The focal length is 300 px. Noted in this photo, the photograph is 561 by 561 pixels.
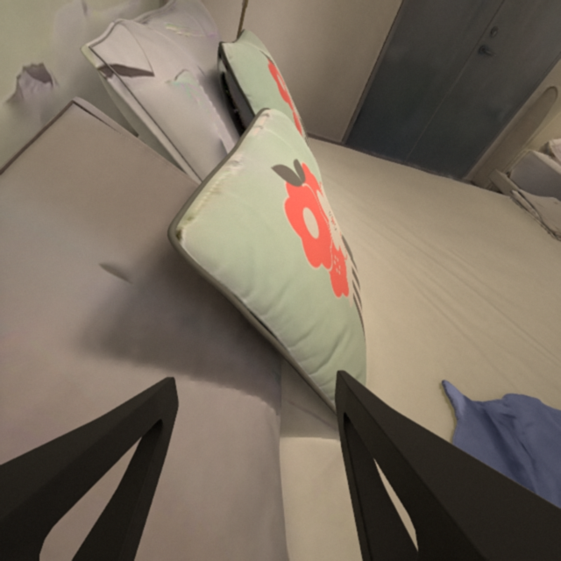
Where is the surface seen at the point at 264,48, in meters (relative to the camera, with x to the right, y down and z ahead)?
(-0.043, -0.608, 0.777)

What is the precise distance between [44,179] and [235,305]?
0.831 feet

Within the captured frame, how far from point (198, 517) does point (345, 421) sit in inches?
8.60

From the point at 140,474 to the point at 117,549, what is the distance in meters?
0.017

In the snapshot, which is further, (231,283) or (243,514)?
(243,514)

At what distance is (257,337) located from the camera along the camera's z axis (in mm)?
394

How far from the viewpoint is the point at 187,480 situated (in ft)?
0.795

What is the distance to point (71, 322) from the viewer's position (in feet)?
0.799

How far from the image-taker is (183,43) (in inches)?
25.06

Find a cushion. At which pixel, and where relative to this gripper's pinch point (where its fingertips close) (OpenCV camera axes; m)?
(264, 263), offset (-0.004, -0.055, 0.138)

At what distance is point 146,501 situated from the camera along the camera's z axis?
0.293 feet

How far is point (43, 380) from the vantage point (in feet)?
0.692

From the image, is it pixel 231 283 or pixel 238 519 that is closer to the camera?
pixel 231 283

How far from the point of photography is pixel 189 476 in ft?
0.804

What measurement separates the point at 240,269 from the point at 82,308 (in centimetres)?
14.5

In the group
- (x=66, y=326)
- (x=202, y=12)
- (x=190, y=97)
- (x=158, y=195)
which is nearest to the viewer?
(x=66, y=326)

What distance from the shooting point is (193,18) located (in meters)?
0.706

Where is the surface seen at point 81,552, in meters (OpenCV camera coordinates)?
(-0.052, 0.071, 0.077)
